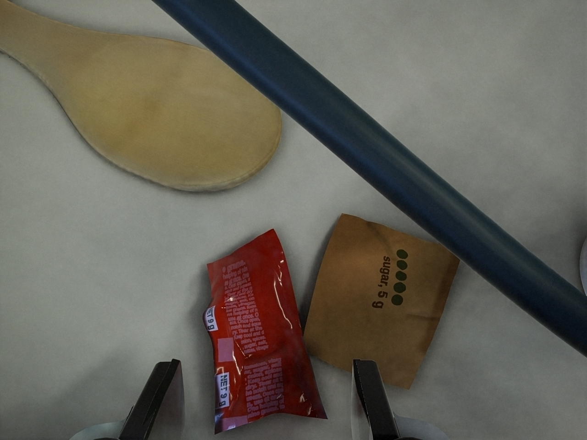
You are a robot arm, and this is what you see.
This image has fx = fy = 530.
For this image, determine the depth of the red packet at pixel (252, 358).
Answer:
17.5 centimeters
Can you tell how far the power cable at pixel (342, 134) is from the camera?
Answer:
8.6 centimeters
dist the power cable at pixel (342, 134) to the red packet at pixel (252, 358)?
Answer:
10.9 centimeters
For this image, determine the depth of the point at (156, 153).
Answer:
21.4 centimeters
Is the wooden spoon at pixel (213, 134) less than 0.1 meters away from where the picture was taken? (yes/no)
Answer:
no
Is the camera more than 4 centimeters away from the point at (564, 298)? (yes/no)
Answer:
yes
